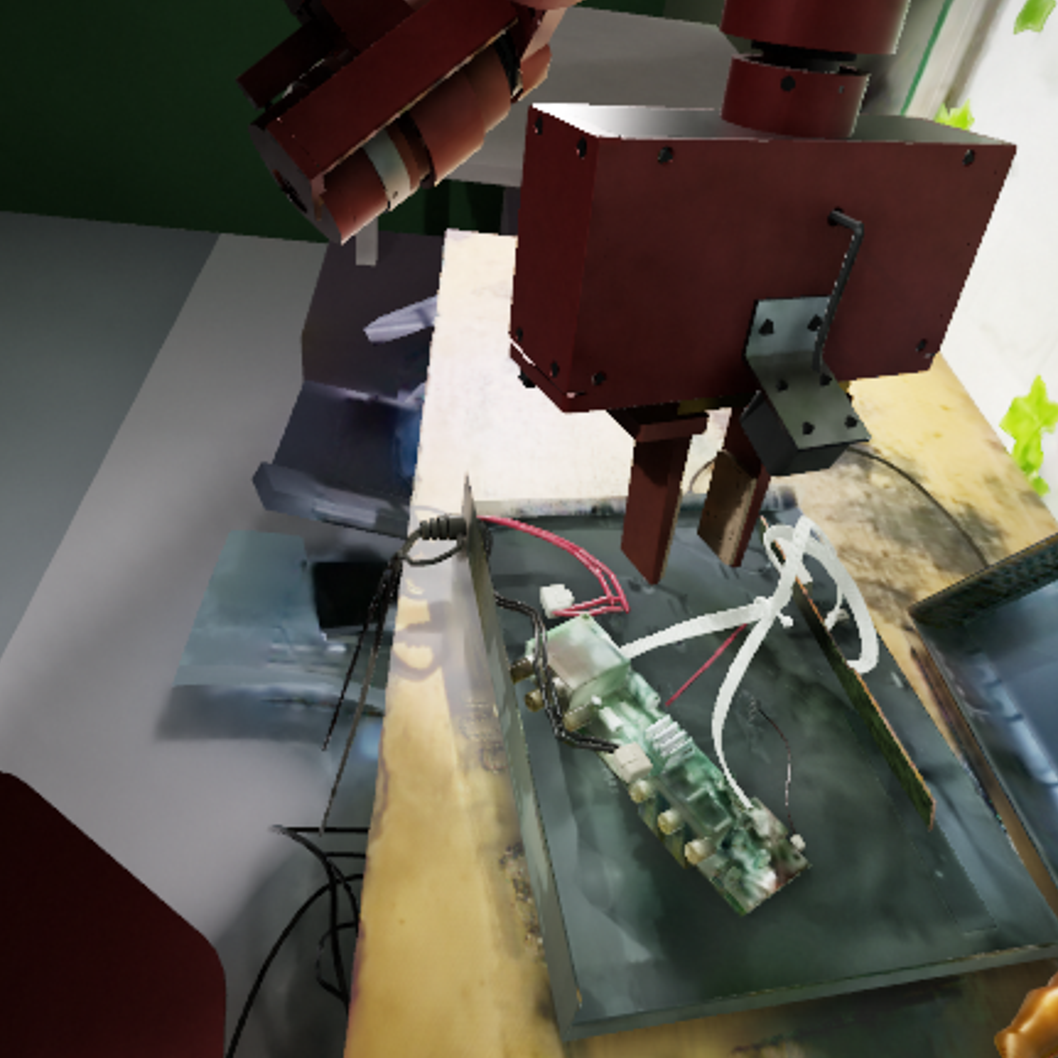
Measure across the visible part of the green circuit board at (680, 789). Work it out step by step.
True span ≈ 13.9 cm
Opposite edges: (547, 644), (775, 892)
Span in pixels = √((775 − 547)² + (892 − 644)²) = 337 px
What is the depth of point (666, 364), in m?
0.248
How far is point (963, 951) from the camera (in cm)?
34.2
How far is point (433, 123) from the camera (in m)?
0.395
